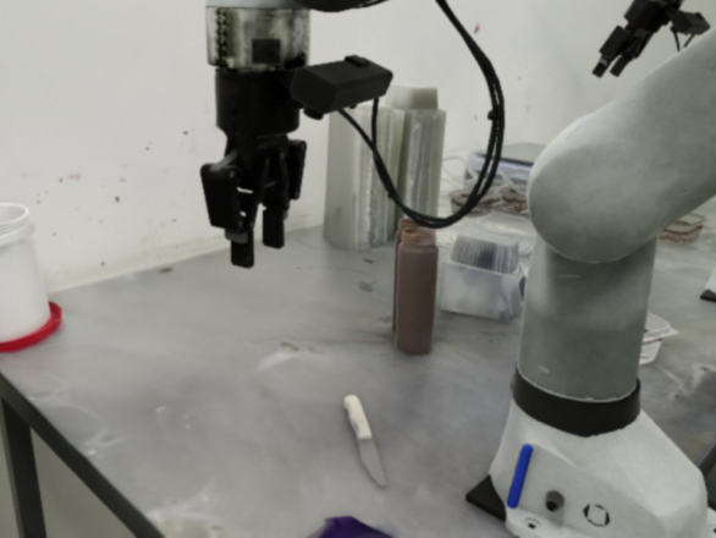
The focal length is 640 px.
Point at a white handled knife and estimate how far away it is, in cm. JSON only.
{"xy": [375, 468], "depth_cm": 70.5}
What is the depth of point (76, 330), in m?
1.052
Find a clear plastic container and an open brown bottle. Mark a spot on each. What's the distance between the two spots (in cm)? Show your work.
Clear plastic container: at (460, 259), depth ~ 111.1 cm
Open brown bottle: at (418, 247), depth ~ 91.9 cm
Gap across the image ~ 10.6 cm
Depth gap = 111.1 - 91.9 = 19.2 cm
Total distance = sqrt(gap across the image**2 + depth gap**2) = sqrt(10.6**2 + 19.2**2) = 21.9 cm
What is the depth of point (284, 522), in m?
0.632
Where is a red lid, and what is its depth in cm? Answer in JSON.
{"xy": [3, 346], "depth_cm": 97.4}
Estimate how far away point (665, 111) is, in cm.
48.1
